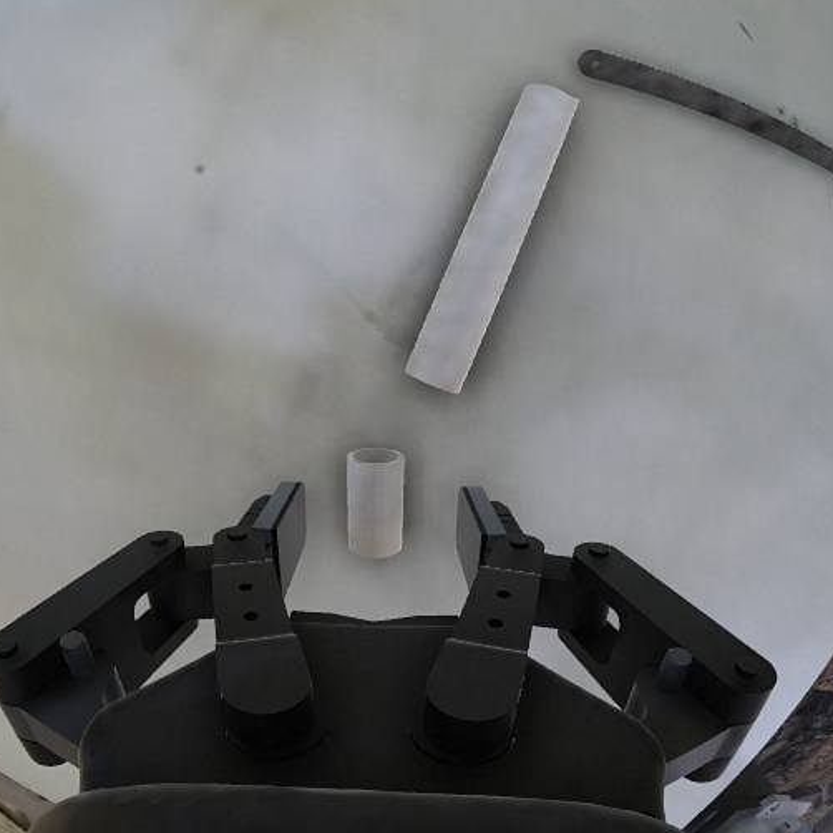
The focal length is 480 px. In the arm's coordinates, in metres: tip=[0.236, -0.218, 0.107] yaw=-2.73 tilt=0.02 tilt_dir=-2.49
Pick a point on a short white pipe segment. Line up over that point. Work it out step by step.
Short white pipe segment: pixel (380, 470)
Going straight down, the gripper lands at: (380, 508)
Offset right in the image ≈ 0.000 m
Offset up in the image ≈ 0.014 m
Image right, in the arm's axes = (cos(yaw), sin(yaw)) = (cos(-2.73), sin(-2.73)) = (-0.916, -0.400)
Image up, in the arm's axes = (-sin(yaw), cos(yaw)) = (0.400, -0.916)
Move = offset right * image right + offset up * image up = 0.000 * (-0.916, -0.400) + 0.014 * (0.400, -0.916) = (0.006, -0.013) m
Target = tip + move = (0.236, -0.218) + (0.006, -0.013) = (0.242, -0.231) m
Distance to move = sqrt(0.006^2 + (-0.013)^2) = 0.014 m
Lined up already (within 0.02 m)? 0.014 < 0.02, so yes
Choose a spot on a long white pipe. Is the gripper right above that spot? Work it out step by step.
Long white pipe: pixel (492, 253)
Going straight down, the gripper lands at: (380, 508)
Offset right in the image ≈ 0.032 m
Offset up in the image ≈ 0.083 m
Image right, in the arm's axes = (cos(yaw), sin(yaw)) = (cos(-2.73), sin(-2.73)) = (-0.916, -0.400)
Image up, in the arm's axes = (-sin(yaw), cos(yaw)) = (0.400, -0.916)
Move = offset right * image right + offset up * image up = 0.032 * (-0.916, -0.400) + 0.083 * (0.400, -0.916) = (0.004, -0.089) m
Target = tip + move = (0.236, -0.218) + (0.004, -0.089) = (0.240, -0.307) m
Distance to move = sqrt(0.004^2 + (-0.089)^2) = 0.089 m
Lined up (within 0.02 m)? 0.089 >= 0.02, so no
